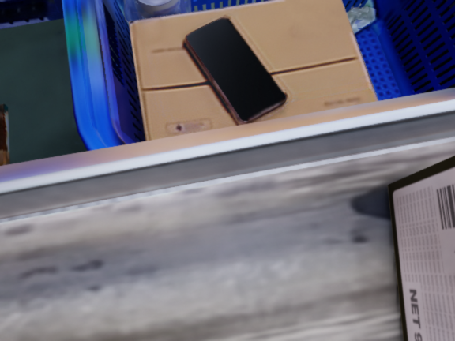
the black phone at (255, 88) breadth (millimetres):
77
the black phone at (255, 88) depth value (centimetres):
48
